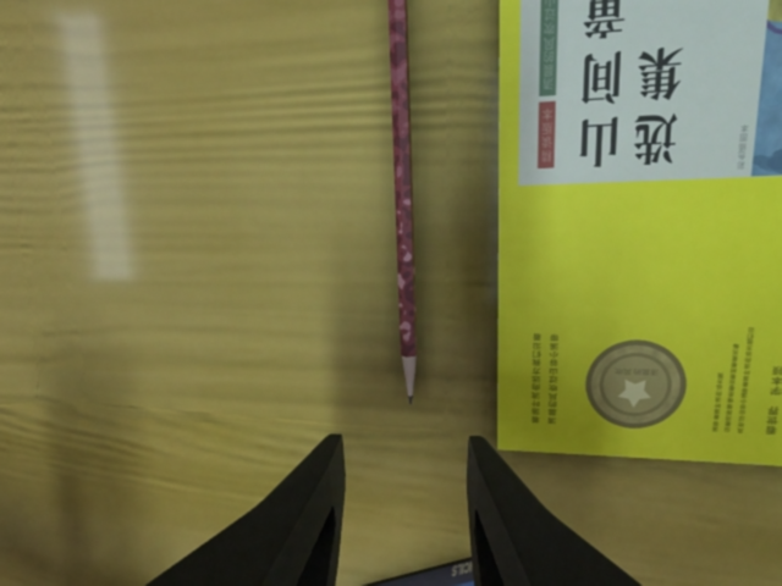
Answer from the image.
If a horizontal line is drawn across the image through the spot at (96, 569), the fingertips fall above it.
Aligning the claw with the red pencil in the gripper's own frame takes 3 mm left and 32 mm up.
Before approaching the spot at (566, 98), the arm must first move 52 mm right and 67 mm up.
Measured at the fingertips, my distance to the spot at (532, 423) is 103 mm.
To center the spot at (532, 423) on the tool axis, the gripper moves 49 mm right and 50 mm down.
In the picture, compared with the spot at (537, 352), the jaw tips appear lower.
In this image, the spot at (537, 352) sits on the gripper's right.
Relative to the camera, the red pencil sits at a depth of 196 mm.
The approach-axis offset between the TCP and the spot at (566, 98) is 101 mm.
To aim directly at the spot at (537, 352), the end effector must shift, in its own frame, down.
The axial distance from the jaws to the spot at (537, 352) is 82 mm.
